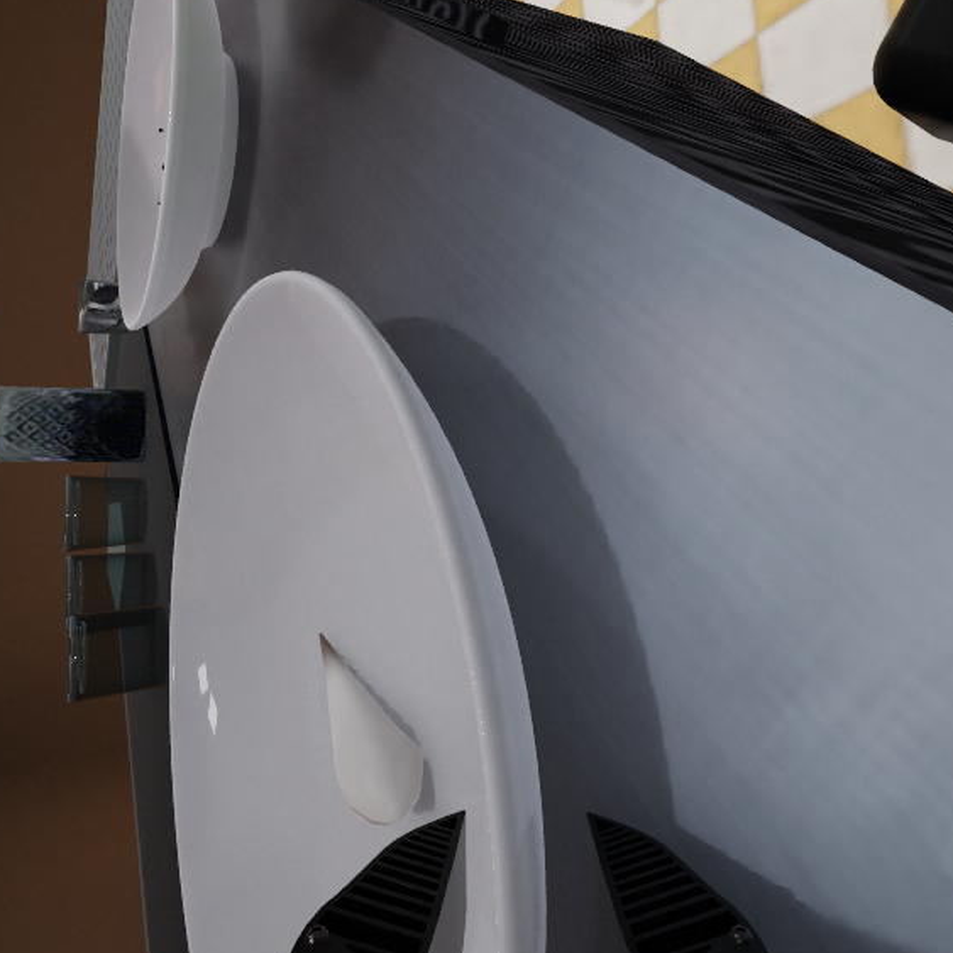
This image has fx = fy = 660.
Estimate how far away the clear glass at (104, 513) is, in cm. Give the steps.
Actual size ≈ 8.0 cm
Edges: (104, 477), (104, 546)
Size in the image = 546 - 477 = 69 px
Distance = focal length × actual size / size in the image = 660 × 8.0 / 69 = 76.5 cm
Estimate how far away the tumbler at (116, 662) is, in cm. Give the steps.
Actual size ≈ 7.8 cm
Edges: (110, 611), (120, 693)
Size in the image = √((120 - 110)² + (693 - 611)²) = 83 px
Distance = focal length × actual size / size in the image = 660 × 7.8 / 83 = 62.0 cm
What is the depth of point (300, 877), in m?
0.287
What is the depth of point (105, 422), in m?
0.762
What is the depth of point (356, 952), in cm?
11.1
